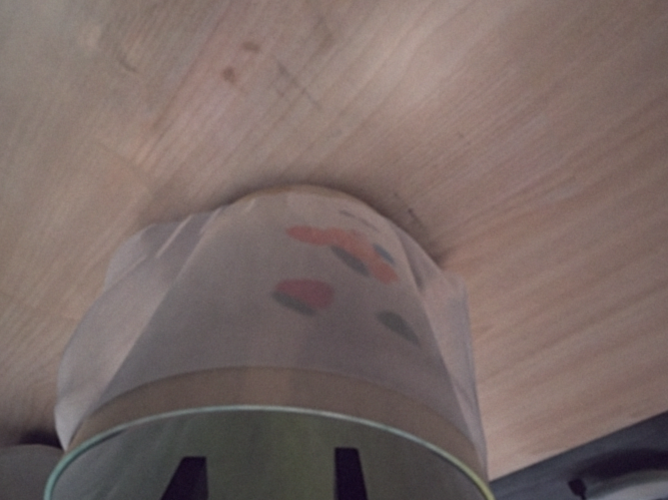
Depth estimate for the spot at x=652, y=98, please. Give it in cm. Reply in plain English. It's about 16.6 cm away.
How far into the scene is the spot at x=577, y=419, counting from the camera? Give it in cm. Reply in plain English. Looks like 30.0 cm.
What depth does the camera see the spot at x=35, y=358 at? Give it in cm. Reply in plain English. 24.3 cm from the camera.
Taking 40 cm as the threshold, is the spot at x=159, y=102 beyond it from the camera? No.
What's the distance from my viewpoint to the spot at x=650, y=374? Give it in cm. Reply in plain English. Maybe 27.2 cm.
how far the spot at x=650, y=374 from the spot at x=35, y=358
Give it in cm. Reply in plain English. Straight line: 45.4 cm.
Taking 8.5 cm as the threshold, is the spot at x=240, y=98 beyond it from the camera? Yes.
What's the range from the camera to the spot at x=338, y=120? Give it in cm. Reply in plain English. About 16.4 cm.
